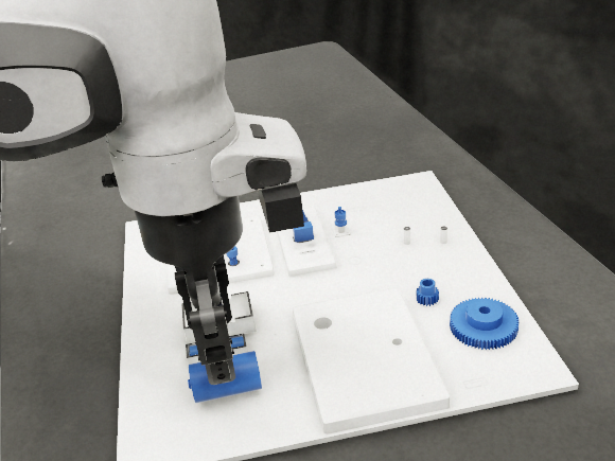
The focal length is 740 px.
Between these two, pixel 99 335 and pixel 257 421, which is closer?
pixel 257 421

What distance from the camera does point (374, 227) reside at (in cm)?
83.5

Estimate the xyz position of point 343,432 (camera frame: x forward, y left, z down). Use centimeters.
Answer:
(59.3, -2.9, 16.3)

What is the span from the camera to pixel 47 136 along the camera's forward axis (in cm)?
43.1

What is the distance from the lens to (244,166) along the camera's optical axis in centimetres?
49.2

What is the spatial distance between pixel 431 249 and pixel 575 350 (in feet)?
0.629

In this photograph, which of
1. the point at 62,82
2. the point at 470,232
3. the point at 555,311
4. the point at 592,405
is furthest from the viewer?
the point at 470,232

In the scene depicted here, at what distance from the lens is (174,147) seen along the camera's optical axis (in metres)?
0.463

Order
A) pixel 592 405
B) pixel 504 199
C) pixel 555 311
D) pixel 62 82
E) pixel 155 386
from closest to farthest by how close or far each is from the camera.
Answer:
pixel 62 82 < pixel 592 405 < pixel 155 386 < pixel 555 311 < pixel 504 199

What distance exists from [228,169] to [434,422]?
0.913ft

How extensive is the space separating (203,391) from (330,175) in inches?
16.36

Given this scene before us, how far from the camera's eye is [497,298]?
71.4cm

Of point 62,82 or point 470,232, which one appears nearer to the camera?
point 62,82

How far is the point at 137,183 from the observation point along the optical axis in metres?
0.482

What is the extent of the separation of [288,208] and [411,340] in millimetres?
217

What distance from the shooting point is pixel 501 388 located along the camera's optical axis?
2.026 ft

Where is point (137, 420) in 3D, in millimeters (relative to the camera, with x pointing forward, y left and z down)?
(624, 143, 160)

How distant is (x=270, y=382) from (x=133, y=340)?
151 millimetres

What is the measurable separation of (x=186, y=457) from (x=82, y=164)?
574 millimetres

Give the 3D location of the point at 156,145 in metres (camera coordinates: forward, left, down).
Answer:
(0.462, 0.094, -0.053)

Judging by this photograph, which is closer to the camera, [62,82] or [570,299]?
[62,82]

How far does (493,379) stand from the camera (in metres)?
0.626

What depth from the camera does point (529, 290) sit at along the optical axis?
28.79 inches
